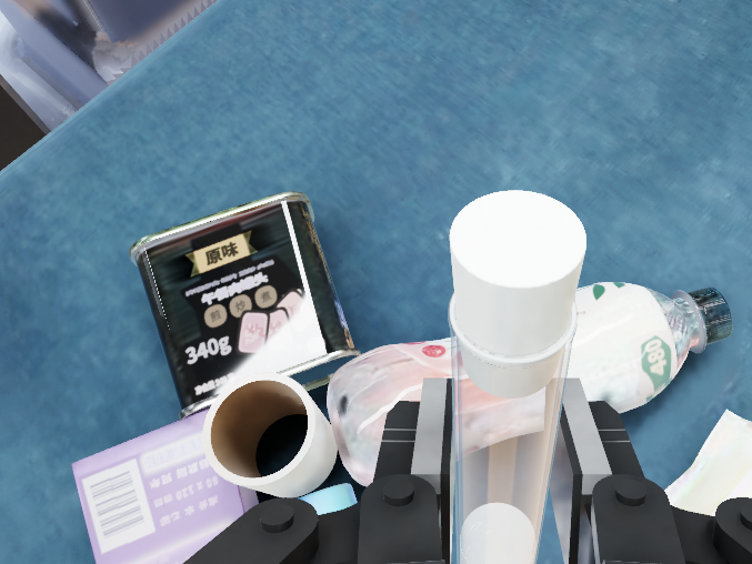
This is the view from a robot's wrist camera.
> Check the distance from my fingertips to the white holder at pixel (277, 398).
approx. 8.8 in
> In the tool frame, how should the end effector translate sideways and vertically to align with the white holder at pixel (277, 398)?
left 3.8 in, down 3.7 in
